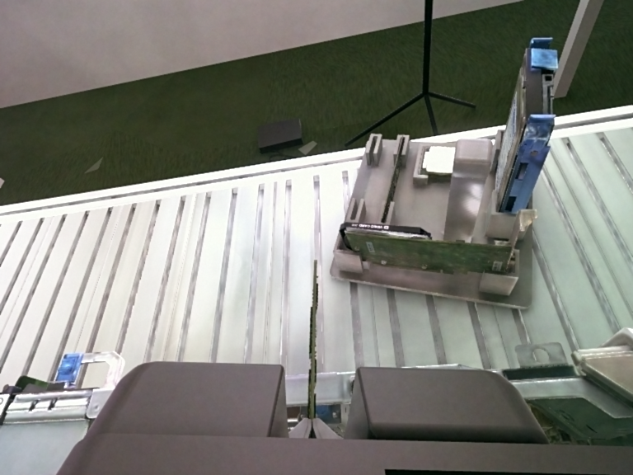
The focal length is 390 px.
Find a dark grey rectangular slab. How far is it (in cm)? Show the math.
Pixel: (278, 132)
Opposite edges: (258, 140), (301, 130)
Span in the image = sqrt((301 - 258)**2 + (140 - 130)**2) = 44 px
True span ~ 20.9 cm
Distance from the camera = focal length * true span / span in the image = 390 * 20.9 / 44 = 185.2 cm
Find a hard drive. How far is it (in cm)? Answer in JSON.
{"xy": [532, 150], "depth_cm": 32.9}
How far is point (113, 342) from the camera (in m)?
0.461
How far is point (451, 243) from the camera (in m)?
0.345
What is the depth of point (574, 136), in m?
0.488
